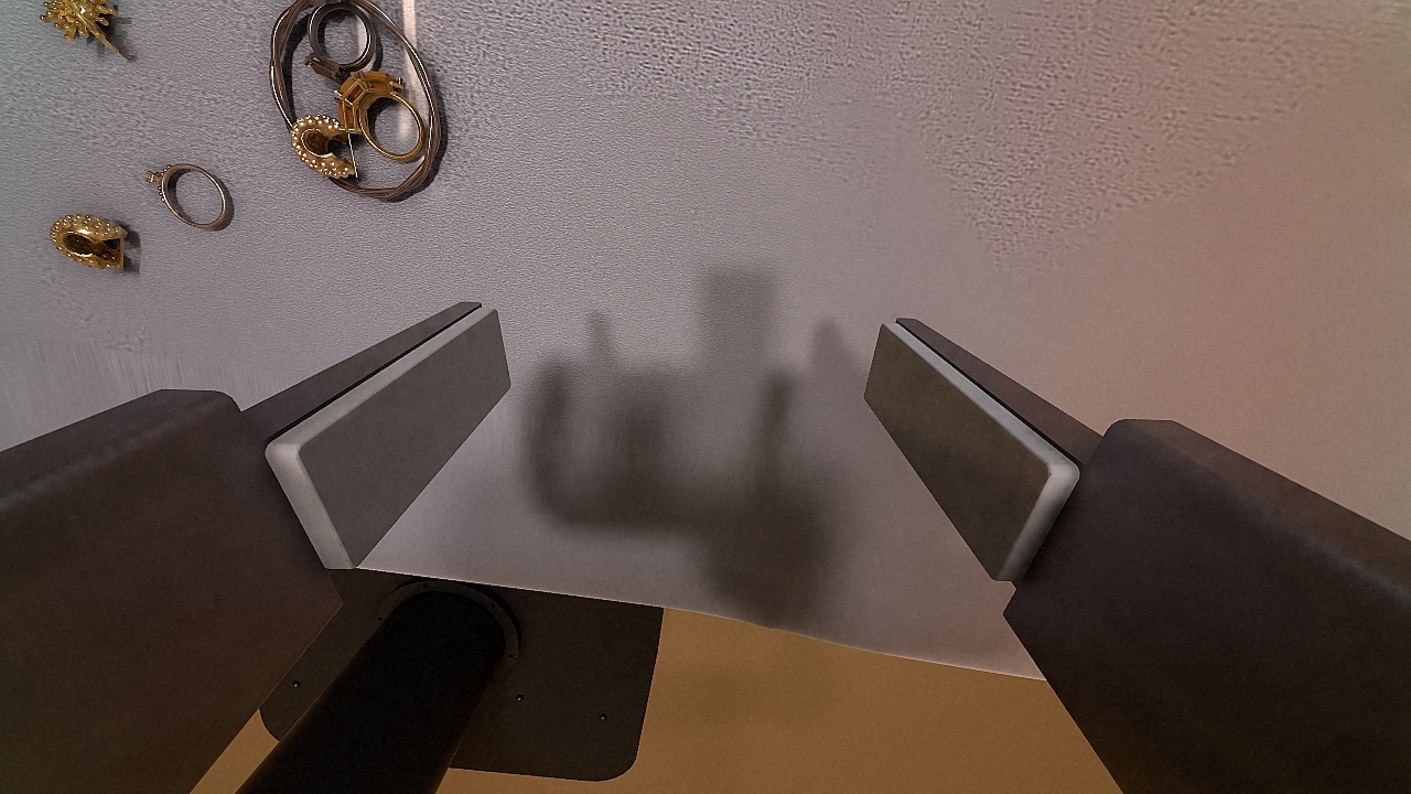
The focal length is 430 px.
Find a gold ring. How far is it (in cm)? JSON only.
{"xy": [359, 93], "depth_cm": 13.4}
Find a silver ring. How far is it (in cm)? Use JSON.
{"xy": [340, 76], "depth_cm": 13.4}
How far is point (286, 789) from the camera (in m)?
0.358
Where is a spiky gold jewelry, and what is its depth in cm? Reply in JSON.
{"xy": [71, 10], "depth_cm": 12.8}
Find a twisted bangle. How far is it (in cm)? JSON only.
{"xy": [421, 70], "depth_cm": 13.4}
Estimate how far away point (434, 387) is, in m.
0.065
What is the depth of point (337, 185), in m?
0.147
